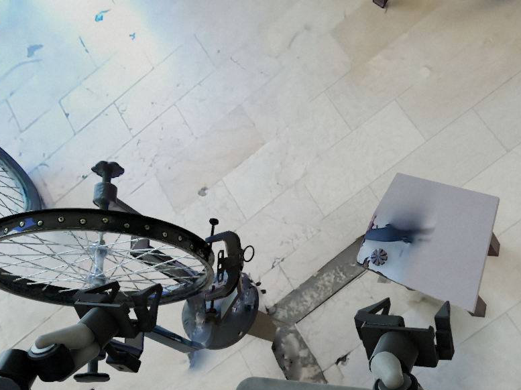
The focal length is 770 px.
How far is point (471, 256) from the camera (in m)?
1.443
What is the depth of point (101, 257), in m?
1.422
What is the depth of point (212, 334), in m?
1.728
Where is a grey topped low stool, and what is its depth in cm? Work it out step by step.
Pixel: (454, 222)
Endpoints: (367, 227), (486, 256)
Span in pixels = √((486 - 367)² + (256 - 227)²) = 122 px
True span ≈ 24.9 cm
Depth = focal length × true span / span in pixels = 770 × 24.9 / 122 = 157.2 cm
